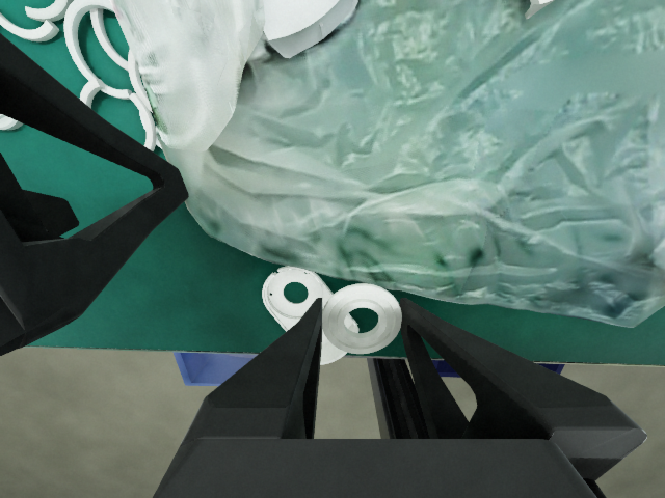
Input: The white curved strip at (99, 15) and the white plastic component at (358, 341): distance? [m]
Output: 0.242 meters
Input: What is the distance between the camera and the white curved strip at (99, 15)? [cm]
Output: 12.2 centimeters
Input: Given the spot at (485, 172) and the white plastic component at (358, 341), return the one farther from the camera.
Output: the spot at (485, 172)
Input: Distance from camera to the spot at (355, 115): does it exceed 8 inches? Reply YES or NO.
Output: NO
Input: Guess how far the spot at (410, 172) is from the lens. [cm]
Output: 14.2 centimeters
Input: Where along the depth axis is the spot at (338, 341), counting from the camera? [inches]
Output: 4.7 inches
